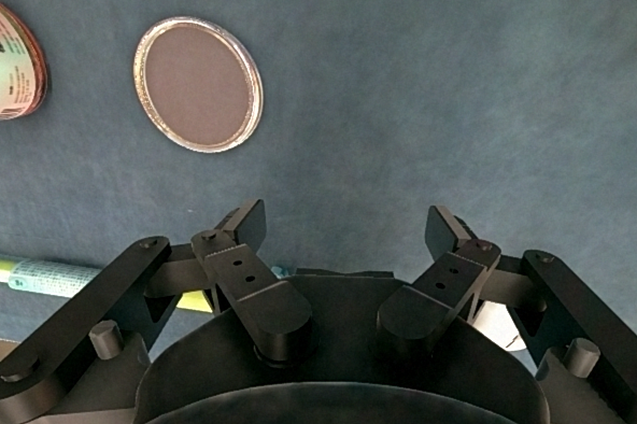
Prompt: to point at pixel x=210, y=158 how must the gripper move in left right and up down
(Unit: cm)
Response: left by 10.7 cm, up by 1.2 cm

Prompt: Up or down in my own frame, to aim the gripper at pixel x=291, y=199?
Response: down

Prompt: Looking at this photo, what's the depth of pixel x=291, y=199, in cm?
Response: 23.0 cm

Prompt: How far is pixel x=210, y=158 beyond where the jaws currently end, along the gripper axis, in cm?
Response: 7.5 cm

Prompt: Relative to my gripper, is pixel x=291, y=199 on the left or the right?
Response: left

